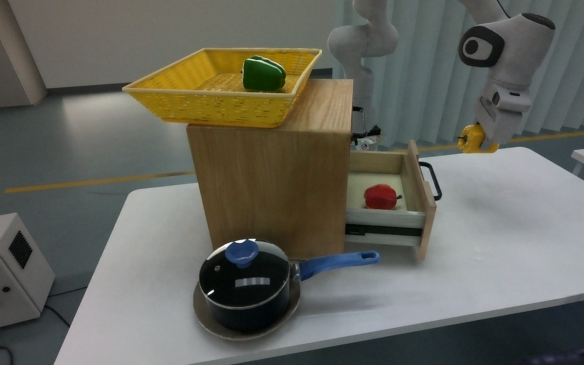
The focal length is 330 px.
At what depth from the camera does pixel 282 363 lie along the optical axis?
1.316 metres

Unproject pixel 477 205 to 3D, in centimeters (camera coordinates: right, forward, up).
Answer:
(52.4, 92.6, -6.6)

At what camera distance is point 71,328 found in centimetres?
63.9

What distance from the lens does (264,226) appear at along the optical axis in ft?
2.387

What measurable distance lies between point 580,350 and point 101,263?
50.64 inches

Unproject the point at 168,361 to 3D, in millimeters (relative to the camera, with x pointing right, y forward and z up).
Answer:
(-219, 579, -317)

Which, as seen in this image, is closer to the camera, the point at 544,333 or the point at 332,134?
the point at 332,134

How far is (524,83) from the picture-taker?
0.719 meters

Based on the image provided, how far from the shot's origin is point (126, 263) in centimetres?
77.9

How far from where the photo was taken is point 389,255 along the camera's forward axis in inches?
30.56

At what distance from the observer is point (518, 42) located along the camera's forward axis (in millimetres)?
688

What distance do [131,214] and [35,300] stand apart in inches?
39.17

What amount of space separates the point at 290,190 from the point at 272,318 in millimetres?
246

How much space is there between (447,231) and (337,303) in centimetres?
37.1

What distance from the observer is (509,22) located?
70.3 centimetres

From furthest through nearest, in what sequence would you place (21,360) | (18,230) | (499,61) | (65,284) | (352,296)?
(65,284), (18,230), (21,360), (499,61), (352,296)

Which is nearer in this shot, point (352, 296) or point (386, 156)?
point (352, 296)
